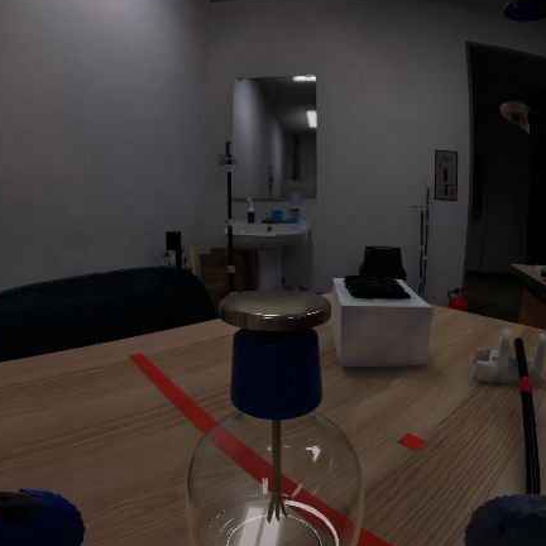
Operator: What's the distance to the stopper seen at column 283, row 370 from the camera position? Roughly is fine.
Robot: 6 inches.
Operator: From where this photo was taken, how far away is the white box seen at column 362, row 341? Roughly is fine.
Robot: 17 inches.
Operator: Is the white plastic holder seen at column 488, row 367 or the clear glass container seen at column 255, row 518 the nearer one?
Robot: The clear glass container.
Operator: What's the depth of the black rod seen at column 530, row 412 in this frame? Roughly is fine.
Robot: 10 inches.
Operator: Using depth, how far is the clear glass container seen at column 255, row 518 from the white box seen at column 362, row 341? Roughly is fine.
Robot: 13 inches.
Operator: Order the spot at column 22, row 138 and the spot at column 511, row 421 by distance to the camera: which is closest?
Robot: The spot at column 511, row 421.
